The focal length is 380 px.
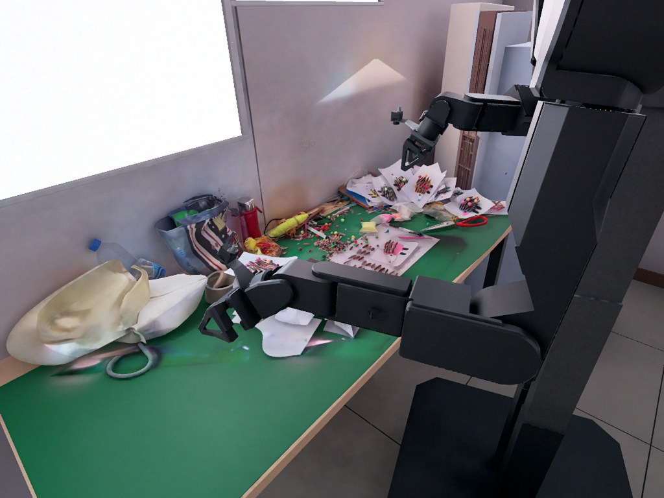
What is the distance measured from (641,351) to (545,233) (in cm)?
187.7

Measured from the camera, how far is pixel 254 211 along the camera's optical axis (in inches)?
45.27

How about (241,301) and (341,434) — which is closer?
(241,301)

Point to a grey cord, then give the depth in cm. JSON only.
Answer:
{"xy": [147, 352], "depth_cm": 82.4}

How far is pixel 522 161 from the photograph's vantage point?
42.2cm

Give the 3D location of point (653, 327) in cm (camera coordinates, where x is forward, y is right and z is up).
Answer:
(189.1, 159.7, -39.2)

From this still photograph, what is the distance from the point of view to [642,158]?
0.515 meters

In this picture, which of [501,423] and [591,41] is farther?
[501,423]

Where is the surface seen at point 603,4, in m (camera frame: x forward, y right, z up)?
(0.315, 0.225, 0.202)

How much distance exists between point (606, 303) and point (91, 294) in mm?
1021

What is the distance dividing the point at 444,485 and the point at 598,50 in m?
1.094

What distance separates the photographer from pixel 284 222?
124.2cm

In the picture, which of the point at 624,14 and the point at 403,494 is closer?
the point at 624,14

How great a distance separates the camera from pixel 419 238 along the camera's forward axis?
1220mm

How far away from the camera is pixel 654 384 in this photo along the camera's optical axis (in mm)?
1605

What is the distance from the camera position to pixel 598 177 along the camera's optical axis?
0.376m

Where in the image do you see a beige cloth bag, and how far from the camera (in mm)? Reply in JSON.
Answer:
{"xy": [65, 336], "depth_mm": 814}

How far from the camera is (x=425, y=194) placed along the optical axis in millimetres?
1371

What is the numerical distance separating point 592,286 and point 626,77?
390mm
